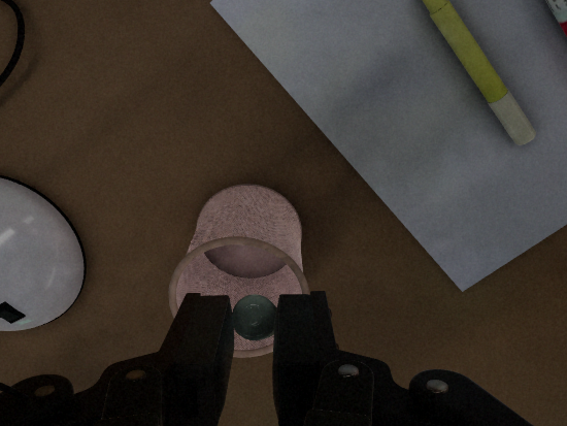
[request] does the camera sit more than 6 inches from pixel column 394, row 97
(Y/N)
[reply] Y
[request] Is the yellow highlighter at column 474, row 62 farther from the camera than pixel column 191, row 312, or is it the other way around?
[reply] the yellow highlighter at column 474, row 62
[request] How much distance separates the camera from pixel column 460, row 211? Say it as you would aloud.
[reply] sixteen inches
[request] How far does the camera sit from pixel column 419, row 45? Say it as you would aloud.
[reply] fourteen inches
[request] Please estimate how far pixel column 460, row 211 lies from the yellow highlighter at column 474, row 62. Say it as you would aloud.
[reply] five inches
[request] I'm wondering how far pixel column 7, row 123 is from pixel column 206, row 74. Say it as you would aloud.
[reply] six inches
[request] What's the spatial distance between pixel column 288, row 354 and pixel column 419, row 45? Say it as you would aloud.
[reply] eleven inches
